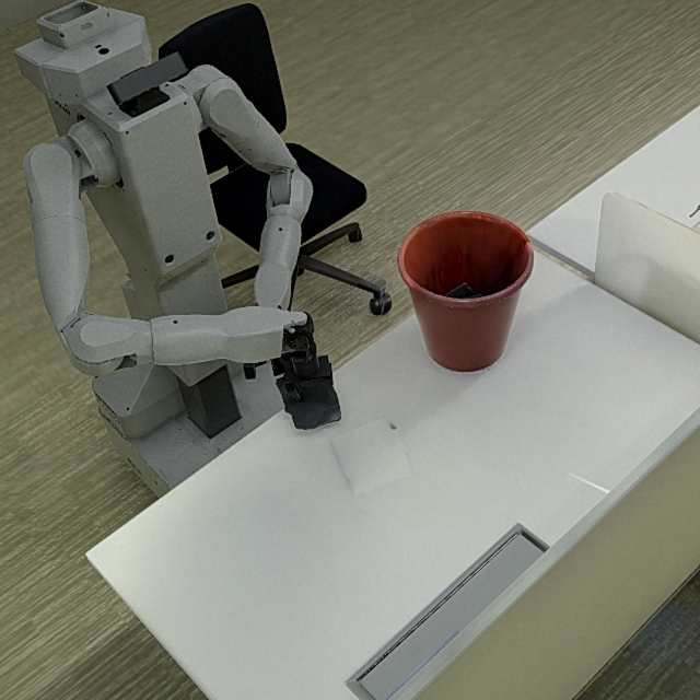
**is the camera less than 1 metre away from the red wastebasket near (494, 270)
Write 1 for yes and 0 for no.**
0

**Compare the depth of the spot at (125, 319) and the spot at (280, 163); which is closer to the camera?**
the spot at (125, 319)

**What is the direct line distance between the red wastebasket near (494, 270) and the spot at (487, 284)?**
0.05 metres

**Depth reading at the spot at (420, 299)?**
2.26 metres

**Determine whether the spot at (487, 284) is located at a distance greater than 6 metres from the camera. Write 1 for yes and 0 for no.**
0

